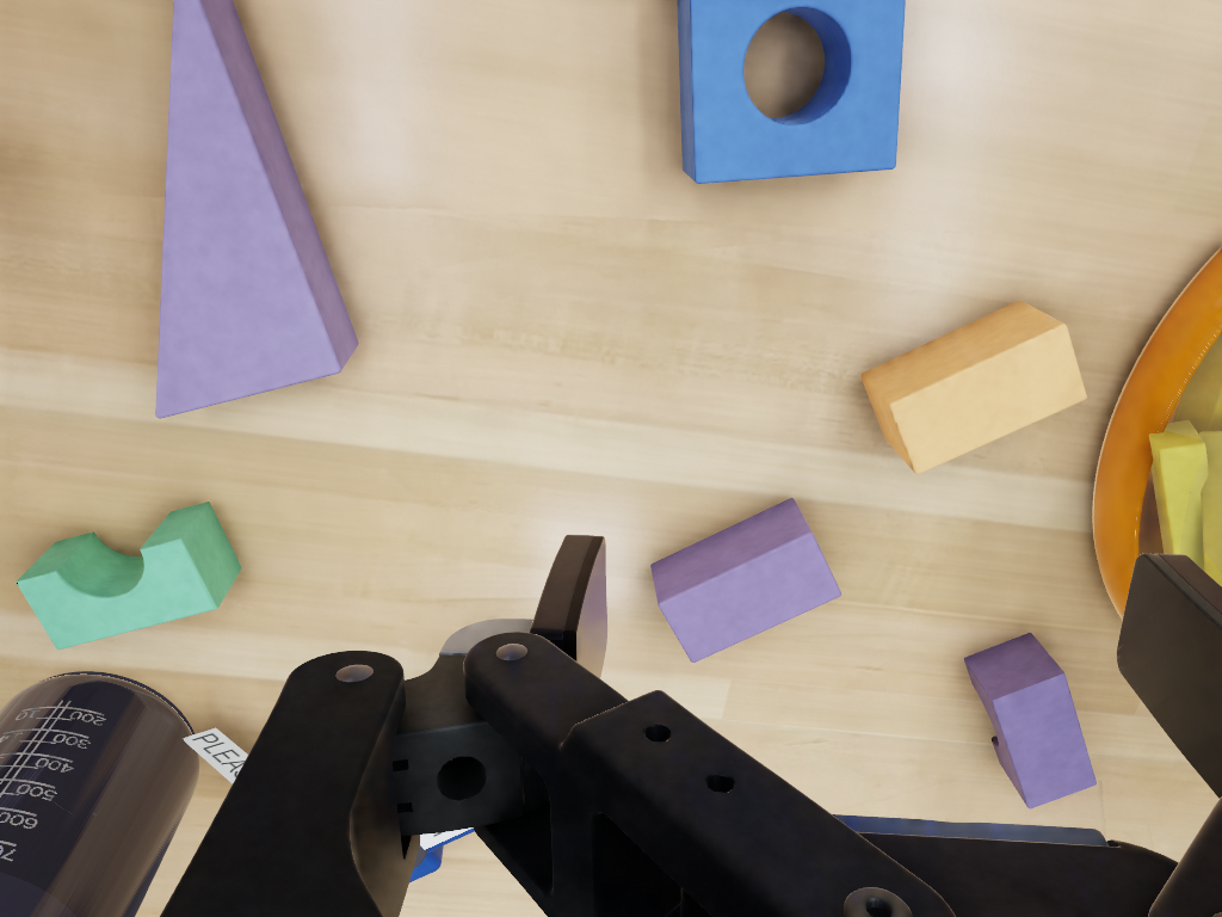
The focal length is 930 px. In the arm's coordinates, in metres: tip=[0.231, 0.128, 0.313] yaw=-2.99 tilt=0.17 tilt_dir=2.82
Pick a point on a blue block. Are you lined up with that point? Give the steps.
Blue block: at (751, 147)
Where the gripper would land: (679, 272)
Gap right in the picture ≈ 0.021 m
Gap up in the picture ≈ 0.053 m
Picture right, in the arm's axes = (cos(yaw), sin(yaw)) = (cos(-2.99), sin(-2.99)) = (-0.989, -0.151)
Picture up, in the arm's axes = (-sin(yaw), cos(yaw)) = (0.151, -0.989)
Move = gap right × picture right + gap up × picture up = 0.021 × (-0.989, -0.151) + 0.053 × (0.151, -0.989) = (-0.013, -0.056) m
New position = tip + move = (0.231, 0.128) + (-0.013, -0.056) = (0.218, 0.072) m
Length of the move = √((-0.013)² + (-0.056)²) = 0.057 m
Lined up (within 0.02 m)? 0.057 ≥ 0.02, so no
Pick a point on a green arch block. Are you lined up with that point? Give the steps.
Green arch block: at (176, 560)
Where the gripper would land: (679, 272)
Gap right in the picture ≈ -0.214 m
Gap up in the picture ≈ -0.106 m
Picture right, in the arm's axes = (cos(yaw), sin(yaw)) = (cos(-2.99), sin(-2.99)) = (-0.989, -0.151)
Picture up, in the arm's axes = (-sin(yaw), cos(yaw)) = (0.151, -0.989)
Move = gap right × picture right + gap up × picture up = -0.214 × (-0.989, -0.151) + (-0.106) × (0.151, -0.989) = (0.196, 0.137) m
New position = tip + move = (0.231, 0.128) + (0.196, 0.137) = (0.427, 0.265) m
Length of the move = √(0.196² + 0.137²) = 0.239 m
Lined up (within 0.02 m)? 0.239 ≥ 0.02, so no
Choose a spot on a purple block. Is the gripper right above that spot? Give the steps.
Purple block: at (759, 565)
Where the gripper would land: (679, 272)
Gap right in the picture ≈ 0.033 m
Gap up in the picture ≈ -0.121 m
Picture right, in the arm's axes = (cos(yaw), sin(yaw)) = (cos(-2.99), sin(-2.99)) = (-0.989, -0.151)
Picture up, in the arm's axes = (-sin(yaw), cos(yaw)) = (0.151, -0.989)
Move = gap right × picture right + gap up × picture up = 0.033 × (-0.989, -0.151) + (-0.121) × (0.151, -0.989) = (-0.051, 0.115) m
New position = tip + move = (0.231, 0.128) + (-0.051, 0.115) = (0.180, 0.243) m
Length of the move = √((-0.051)² + 0.115²) = 0.126 m
Lined up (within 0.02 m)? 0.126 ≥ 0.02, so no
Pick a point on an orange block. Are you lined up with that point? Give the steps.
Orange block: at (920, 412)
Where the gripper would land: (679, 272)
Gap right in the picture ≈ 0.094 m
Gap up in the picture ≈ -0.051 m
Picture right, in the arm's axes = (cos(yaw), sin(yaw)) = (cos(-2.99), sin(-2.99)) = (-0.989, -0.151)
Picture up, in the arm's axes = (-sin(yaw), cos(yaw)) = (0.151, -0.989)
Move = gap right × picture right + gap up × picture up = 0.094 × (-0.989, -0.151) + (-0.051) × (0.151, -0.989) = (-0.101, 0.036) m
New position = tip + move = (0.231, 0.128) + (-0.101, 0.036) = (0.130, 0.164) m
Length of the move = √((-0.101)² + 0.036²) = 0.107 m
Lined up (within 0.02 m)? 0.107 ≥ 0.02, so no
